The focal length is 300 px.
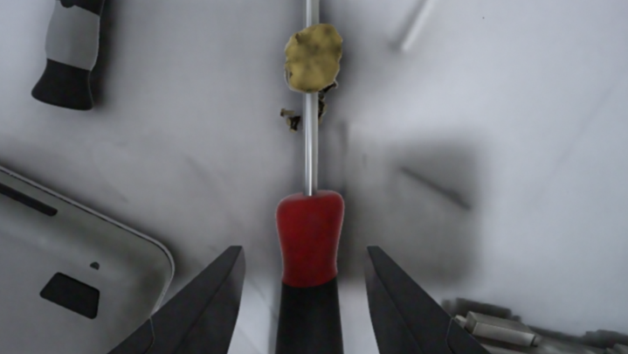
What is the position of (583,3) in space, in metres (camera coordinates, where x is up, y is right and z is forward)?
(0.063, 0.099, 0.109)

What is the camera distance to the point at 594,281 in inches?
5.13

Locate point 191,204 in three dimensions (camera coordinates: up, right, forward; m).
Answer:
(-0.011, -0.050, 0.122)

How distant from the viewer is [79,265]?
107 millimetres

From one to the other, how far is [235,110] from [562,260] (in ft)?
0.494

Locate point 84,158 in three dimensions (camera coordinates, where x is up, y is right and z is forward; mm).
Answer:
(7, -92, 118)

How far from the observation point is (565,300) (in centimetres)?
13.2

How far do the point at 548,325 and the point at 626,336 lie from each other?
0.037 metres

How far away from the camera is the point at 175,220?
0.404 ft

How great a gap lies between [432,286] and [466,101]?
3.09 inches

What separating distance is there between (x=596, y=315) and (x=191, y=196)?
0.185m

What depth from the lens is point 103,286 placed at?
0.108 metres

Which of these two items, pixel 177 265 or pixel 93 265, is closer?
pixel 93 265

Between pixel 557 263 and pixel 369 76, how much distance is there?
0.114m

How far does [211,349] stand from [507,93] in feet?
0.431

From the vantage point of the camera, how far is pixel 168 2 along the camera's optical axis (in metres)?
0.107

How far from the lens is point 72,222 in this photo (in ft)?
0.358

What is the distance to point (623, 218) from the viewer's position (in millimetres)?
125

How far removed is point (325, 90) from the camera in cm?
10.9
